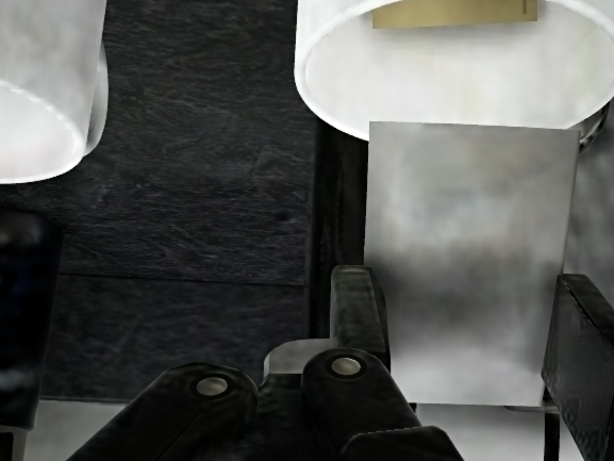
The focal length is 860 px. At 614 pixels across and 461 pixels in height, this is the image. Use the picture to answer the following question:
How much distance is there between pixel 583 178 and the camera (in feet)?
0.947

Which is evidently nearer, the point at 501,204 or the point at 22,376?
the point at 501,204

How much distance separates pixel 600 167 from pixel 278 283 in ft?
1.416

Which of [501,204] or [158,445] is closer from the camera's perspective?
[158,445]

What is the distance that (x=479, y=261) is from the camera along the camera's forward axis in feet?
0.526

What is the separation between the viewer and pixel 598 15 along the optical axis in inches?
6.85

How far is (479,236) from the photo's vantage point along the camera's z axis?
159 mm

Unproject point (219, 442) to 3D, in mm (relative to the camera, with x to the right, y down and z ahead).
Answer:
(-11, 26, 108)

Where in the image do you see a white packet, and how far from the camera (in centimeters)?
(451, 248), 15.9 centimeters

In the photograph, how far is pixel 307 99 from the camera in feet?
0.697

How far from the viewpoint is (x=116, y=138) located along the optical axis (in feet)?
1.488

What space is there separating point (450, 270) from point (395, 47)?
10.2 cm

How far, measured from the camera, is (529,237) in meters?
0.158

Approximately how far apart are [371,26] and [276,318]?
1.523ft

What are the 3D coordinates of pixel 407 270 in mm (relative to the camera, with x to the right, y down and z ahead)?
(19, 8, 161)

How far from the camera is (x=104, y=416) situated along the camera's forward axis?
2.216 feet

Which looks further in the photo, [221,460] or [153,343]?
[153,343]
